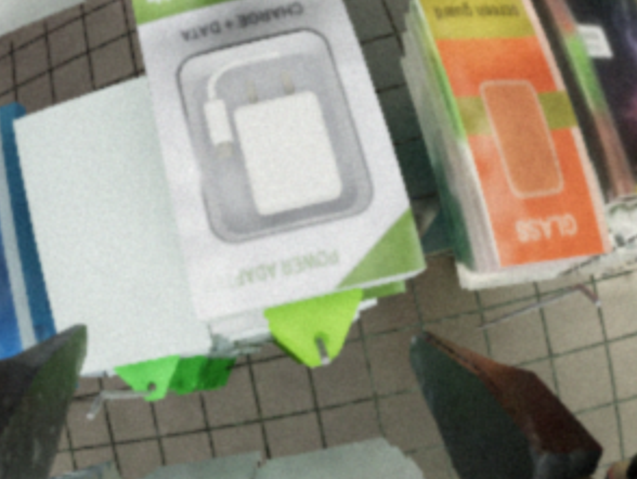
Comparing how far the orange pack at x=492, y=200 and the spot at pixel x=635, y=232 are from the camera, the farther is the spot at pixel x=635, y=232.
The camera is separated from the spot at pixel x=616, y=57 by 12.7 in.
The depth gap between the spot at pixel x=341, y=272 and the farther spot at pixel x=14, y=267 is 2.7 in.
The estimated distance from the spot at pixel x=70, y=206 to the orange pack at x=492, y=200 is 9.1 in.
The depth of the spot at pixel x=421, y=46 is 13.8 in.
